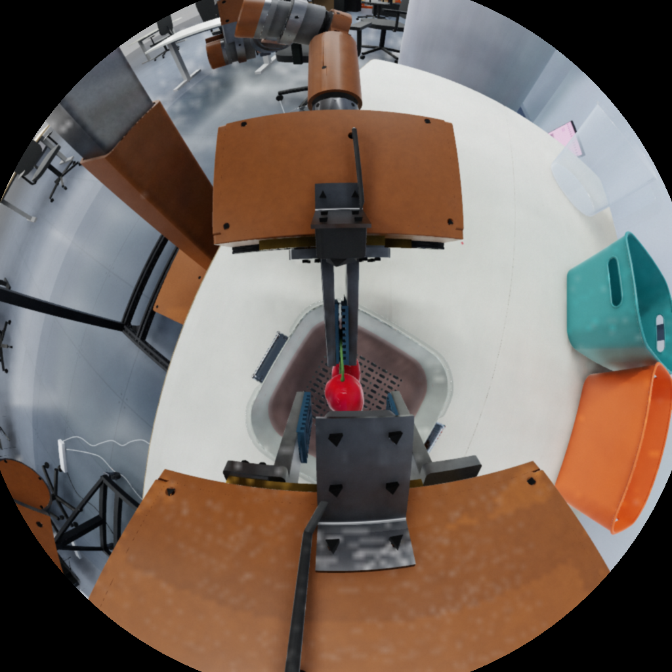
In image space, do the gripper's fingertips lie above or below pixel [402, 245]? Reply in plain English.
In the image, the gripper's fingertips are below pixel [402, 245].
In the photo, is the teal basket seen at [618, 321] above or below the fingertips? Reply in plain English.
The teal basket seen at [618, 321] appears above the fingertips in the photo.
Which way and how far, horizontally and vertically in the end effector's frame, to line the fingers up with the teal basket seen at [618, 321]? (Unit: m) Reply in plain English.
Aligning the claw with the teal basket seen at [618, 321] in the tool frame takes 0.354 metres right and 0.059 metres up.
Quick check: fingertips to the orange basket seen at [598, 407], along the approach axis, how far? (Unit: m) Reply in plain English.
Projected onto the approach axis, the distance from the fingertips to the orange basket seen at [598, 407] comes to 0.031 metres.
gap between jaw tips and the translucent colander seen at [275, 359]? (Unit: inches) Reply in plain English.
The gap between the jaw tips and the translucent colander seen at [275, 359] is about 3.0 inches.
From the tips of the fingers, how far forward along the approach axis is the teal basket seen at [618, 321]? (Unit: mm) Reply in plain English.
Ignoring sideways offset, the teal basket seen at [618, 321] is ahead of the fingertips along the gripper's pointing direction by 29 millimetres.
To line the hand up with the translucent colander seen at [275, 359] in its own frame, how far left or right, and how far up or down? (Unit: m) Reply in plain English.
Aligning the claw with the translucent colander seen at [275, 359] in the gripper's frame takes 0.058 metres left and 0.013 metres up.
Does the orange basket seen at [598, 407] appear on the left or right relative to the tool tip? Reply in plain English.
Compared with the jaws, the orange basket seen at [598, 407] is off to the right.
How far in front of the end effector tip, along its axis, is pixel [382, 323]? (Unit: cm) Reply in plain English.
In the gripper's forward direction, the gap from the tips to pixel [382, 323] measures 6.0 centimetres.
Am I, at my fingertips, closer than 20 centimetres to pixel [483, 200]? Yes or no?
No.
